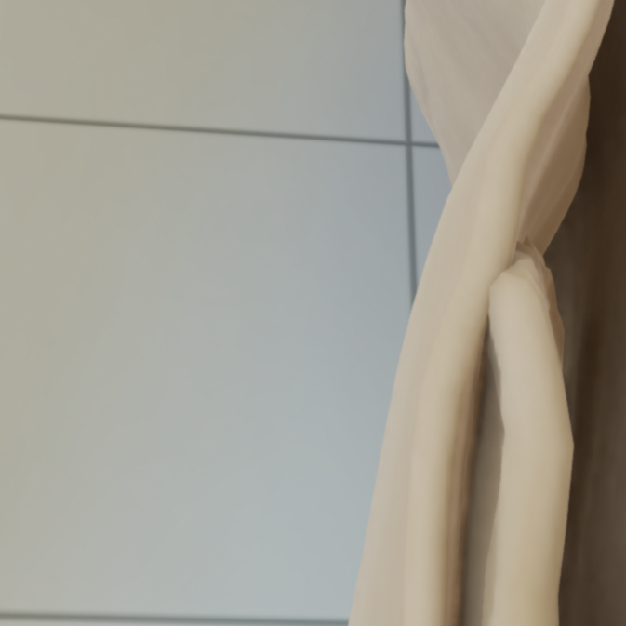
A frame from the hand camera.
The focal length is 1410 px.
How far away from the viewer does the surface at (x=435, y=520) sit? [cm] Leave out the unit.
11.3
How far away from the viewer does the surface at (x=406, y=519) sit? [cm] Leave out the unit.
11.4
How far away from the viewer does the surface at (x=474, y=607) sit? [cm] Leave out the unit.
11.5
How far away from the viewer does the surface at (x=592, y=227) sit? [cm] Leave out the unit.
28.8
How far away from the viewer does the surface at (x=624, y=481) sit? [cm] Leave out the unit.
21.4
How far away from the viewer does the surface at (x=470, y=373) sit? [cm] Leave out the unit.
12.6
